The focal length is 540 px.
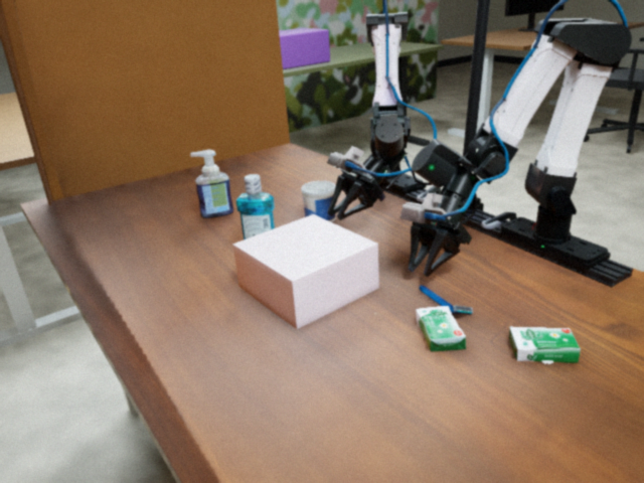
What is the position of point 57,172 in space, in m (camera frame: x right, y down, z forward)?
(-0.733, -0.191, 1.506)

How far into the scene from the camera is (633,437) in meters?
0.658

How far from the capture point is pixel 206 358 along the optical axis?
2.772 ft

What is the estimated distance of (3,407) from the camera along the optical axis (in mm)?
1860

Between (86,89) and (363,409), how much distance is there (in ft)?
3.963

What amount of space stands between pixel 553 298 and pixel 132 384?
703 mm

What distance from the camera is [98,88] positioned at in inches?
58.77

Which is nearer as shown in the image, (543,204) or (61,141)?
(543,204)

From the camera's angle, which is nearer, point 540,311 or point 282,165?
point 540,311

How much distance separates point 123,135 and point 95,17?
0.316 m

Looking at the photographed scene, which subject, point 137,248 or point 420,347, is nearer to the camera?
point 420,347

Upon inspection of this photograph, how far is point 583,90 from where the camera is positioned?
0.918 meters

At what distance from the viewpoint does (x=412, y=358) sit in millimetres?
815

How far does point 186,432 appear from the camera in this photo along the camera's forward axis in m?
0.710

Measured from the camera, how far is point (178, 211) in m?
1.392

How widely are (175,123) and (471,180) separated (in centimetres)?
100.4

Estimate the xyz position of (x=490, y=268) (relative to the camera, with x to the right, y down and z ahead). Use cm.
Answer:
(32.4, 5.1, 104.2)
